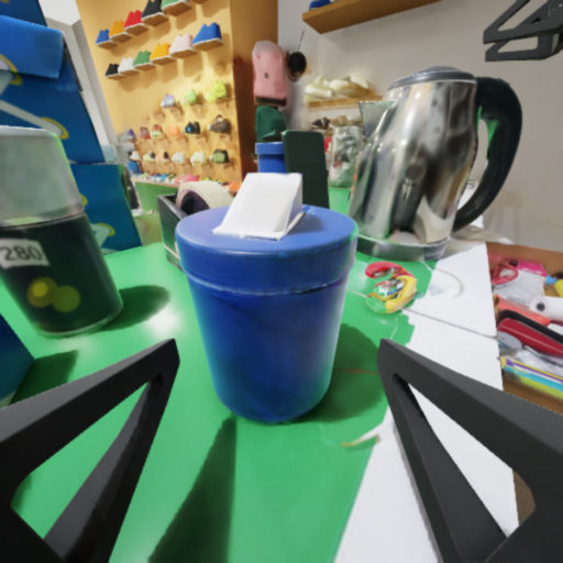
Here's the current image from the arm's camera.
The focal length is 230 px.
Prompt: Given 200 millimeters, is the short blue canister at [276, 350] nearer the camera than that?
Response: yes

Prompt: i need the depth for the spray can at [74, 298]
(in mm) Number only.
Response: 178

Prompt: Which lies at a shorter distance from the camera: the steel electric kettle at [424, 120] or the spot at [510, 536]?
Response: spot at [510, 536]

